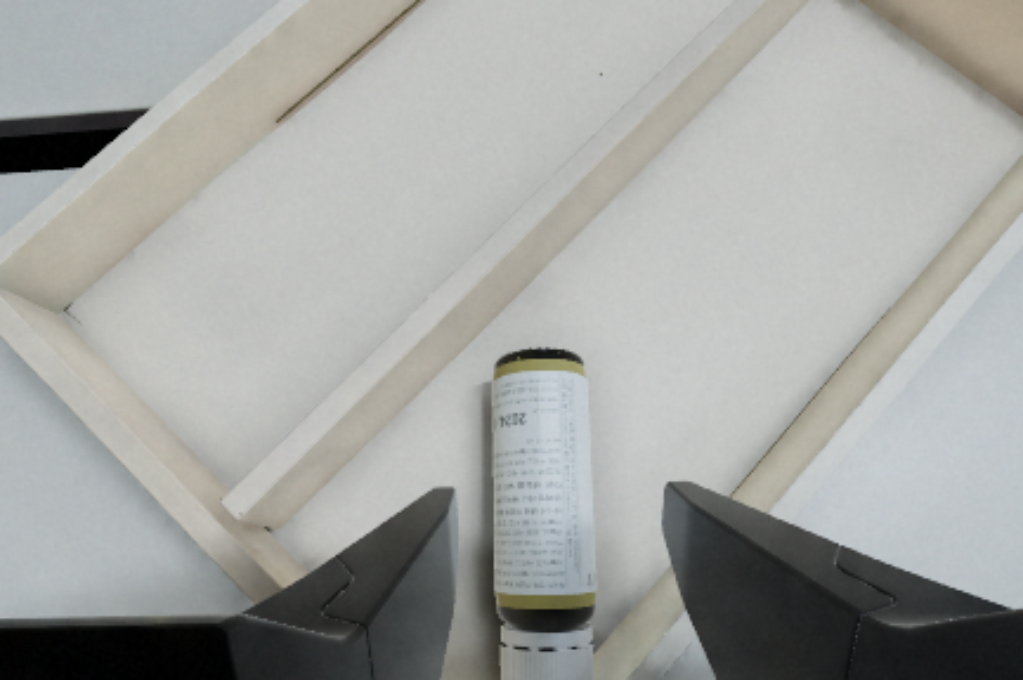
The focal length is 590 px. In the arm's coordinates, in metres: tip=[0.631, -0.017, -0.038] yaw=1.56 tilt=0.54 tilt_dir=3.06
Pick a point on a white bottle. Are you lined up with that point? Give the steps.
White bottle: at (549, 402)
Spot straight below the gripper: (546, 516)
Gap right in the image ~ 0.002 m
Gap up in the image ~ 0.026 m
Image right, in the arm's axes = (cos(yaw), sin(yaw)) = (cos(1.56), sin(1.56)) = (0.011, 1.000)
Image up, in the arm's axes = (-sin(yaw), cos(yaw)) = (-1.000, 0.011)
Move = gap right * image right + gap up * image up = 0.002 * (0.011, 1.000) + 0.026 * (-1.000, 0.011) = (-0.026, 0.002) m
Target = tip + move = (0.631, -0.017) + (-0.026, 0.002) = (0.605, -0.015) m
Length of the move = sqrt((-0.026)**2 + 0.002**2) = 0.026 m
Lined up (within 0.02 m)? 0.026 >= 0.02, so no
